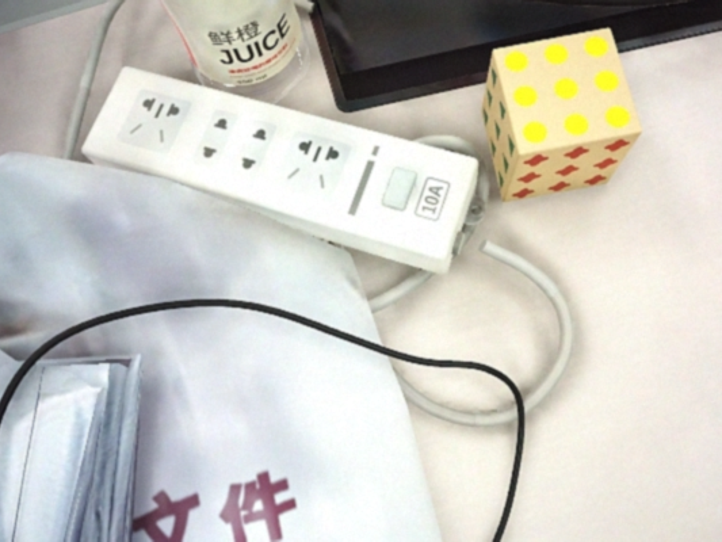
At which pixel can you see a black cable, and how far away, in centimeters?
(495, 371), 29.8 centimeters

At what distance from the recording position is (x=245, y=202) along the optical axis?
319 mm

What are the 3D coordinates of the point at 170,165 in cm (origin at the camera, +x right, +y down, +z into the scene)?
(-9.4, -5.2, 32.7)

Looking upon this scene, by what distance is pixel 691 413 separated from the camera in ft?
1.02

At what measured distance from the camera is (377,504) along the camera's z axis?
0.29 metres

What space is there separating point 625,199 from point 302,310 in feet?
0.59

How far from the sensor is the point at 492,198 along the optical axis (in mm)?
350

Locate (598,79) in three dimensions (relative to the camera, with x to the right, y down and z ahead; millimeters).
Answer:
(109, -88, 301)

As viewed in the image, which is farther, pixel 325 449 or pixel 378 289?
pixel 378 289

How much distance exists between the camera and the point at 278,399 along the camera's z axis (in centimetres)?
29.6

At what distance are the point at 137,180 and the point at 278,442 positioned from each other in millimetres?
132

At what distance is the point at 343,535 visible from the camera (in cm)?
28.2

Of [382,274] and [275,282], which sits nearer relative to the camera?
[275,282]

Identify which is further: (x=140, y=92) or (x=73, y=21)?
(x=73, y=21)

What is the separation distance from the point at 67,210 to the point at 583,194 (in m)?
0.25

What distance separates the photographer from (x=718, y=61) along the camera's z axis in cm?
36.2

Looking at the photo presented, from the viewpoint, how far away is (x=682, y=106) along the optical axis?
35.6 cm

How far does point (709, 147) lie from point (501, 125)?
12.3cm
